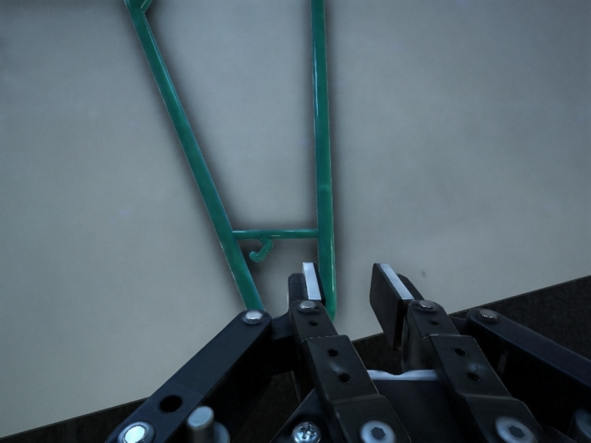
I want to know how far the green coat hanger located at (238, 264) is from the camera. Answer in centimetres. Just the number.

18.6

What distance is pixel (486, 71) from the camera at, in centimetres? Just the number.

23.3

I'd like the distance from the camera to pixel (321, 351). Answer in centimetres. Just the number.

8.7

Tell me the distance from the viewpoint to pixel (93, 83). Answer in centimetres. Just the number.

21.4

